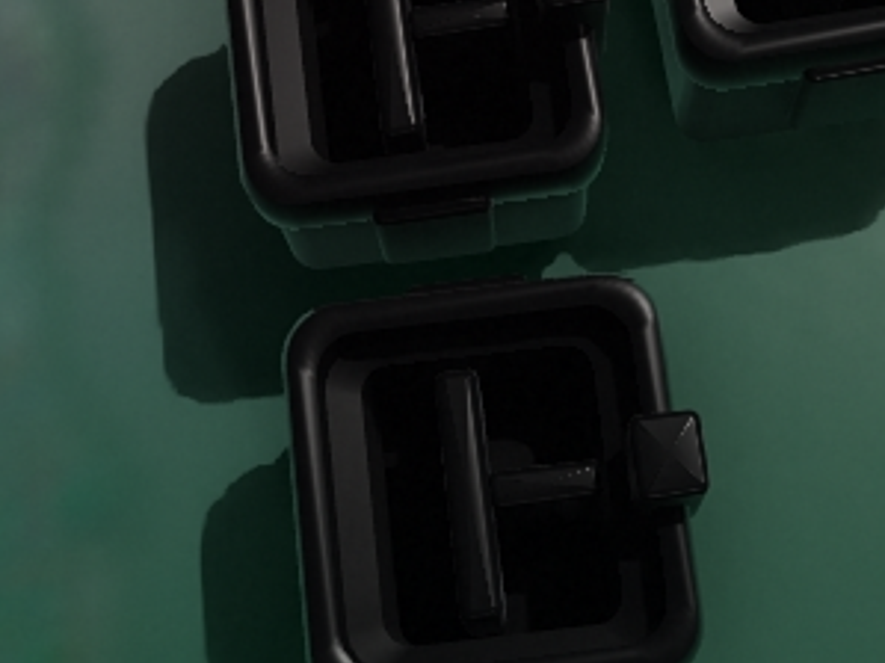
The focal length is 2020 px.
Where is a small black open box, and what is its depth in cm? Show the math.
Location: (486, 531)
Endpoints: (296, 517), (709, 483)
Size in the image = sqrt((709 - 296)^2 + (517 - 483)^2) = 414 px
Physical size: about 3.0 cm
Distance = focal length * physical size / size in the image = 2020 * 3.0 / 414 = 14.6 cm
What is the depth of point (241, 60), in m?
0.157
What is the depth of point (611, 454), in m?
0.151
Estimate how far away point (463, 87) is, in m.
0.172
